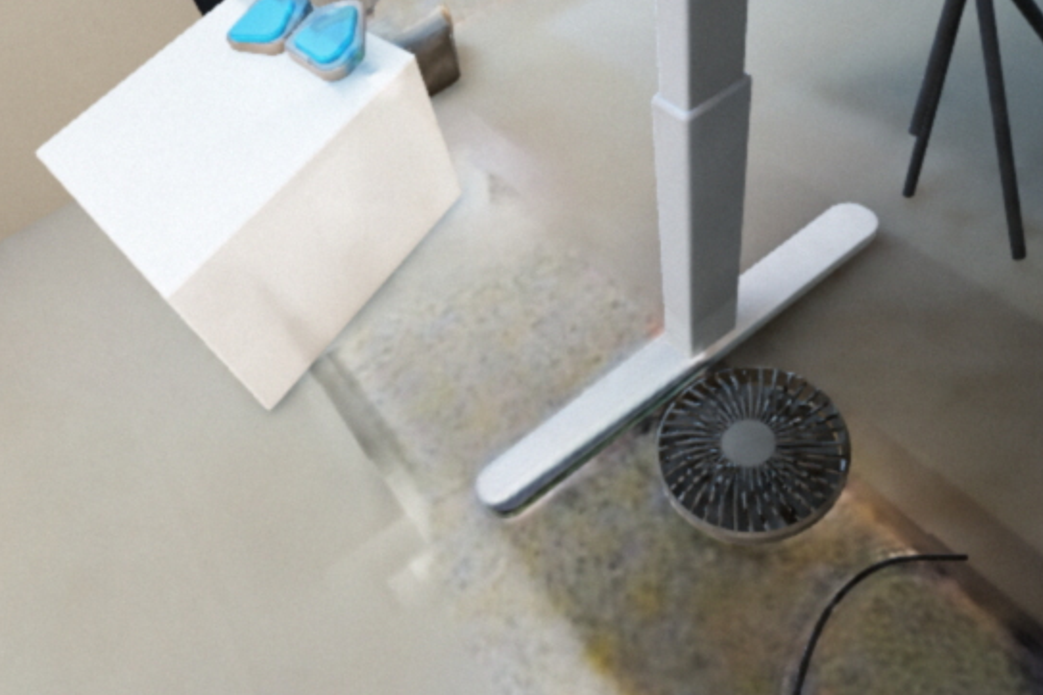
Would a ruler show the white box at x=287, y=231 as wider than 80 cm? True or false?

false

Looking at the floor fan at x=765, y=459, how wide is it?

20.7 cm

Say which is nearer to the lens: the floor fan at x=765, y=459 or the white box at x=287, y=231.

the floor fan

